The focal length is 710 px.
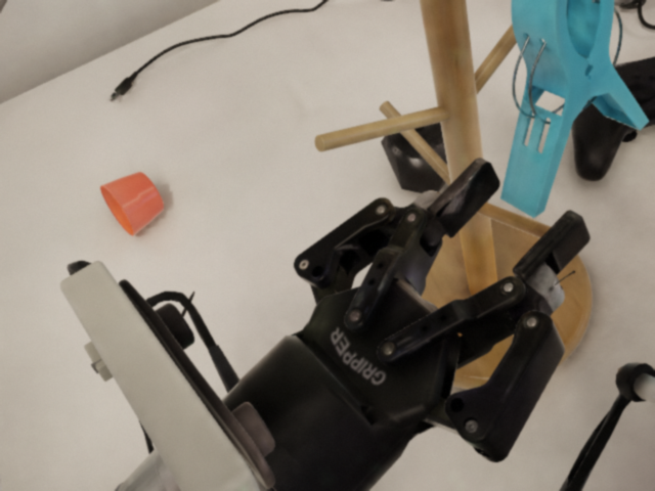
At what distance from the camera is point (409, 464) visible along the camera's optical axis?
0.513m

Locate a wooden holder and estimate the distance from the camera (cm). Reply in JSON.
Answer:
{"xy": [451, 52], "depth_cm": 36.6}

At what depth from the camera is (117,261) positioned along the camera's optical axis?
70.5 cm

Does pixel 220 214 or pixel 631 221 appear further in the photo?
pixel 220 214

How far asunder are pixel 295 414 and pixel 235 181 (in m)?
0.469

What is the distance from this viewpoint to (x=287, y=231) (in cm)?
67.2

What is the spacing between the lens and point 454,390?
1.764 feet

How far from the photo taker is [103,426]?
1.960ft

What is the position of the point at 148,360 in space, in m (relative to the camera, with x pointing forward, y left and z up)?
(0.252, 0.064, -0.041)

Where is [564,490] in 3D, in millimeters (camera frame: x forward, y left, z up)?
(220, -74, -76)

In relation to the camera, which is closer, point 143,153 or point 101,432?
point 101,432

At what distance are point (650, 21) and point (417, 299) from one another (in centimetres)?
54.7

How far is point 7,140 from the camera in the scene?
2.854ft

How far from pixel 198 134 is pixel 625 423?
521 millimetres

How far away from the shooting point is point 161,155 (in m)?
0.781

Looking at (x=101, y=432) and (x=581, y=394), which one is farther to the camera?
(x=101, y=432)

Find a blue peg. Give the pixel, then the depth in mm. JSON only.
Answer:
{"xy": [579, 29], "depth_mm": 301}

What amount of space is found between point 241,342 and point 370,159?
0.224 meters

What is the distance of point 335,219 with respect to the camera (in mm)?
665

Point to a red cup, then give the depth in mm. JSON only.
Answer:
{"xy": [135, 208], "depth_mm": 685}
